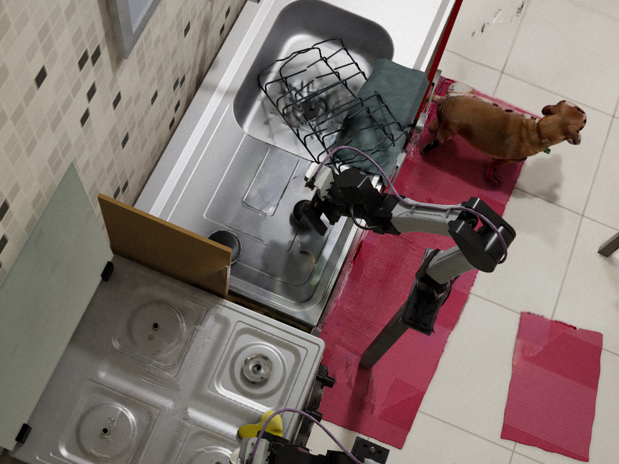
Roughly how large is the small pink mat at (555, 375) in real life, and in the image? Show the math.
Real span ≈ 45.9 cm
Opposite edges: (544, 450), (564, 322)
Span in the image = √((564 - 544)² + (450 - 322)²) = 130 px
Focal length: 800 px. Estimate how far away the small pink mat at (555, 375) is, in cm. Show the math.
Depth = focal length · real span / span in the image = 800 · 45.9 / 130 = 282.5 cm
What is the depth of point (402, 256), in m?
2.872
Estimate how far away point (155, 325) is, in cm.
185.3
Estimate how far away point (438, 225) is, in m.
1.607
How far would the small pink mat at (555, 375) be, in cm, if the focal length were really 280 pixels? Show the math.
Depth = focal length · real span / span in the image = 280 · 45.9 / 130 = 98.9 cm
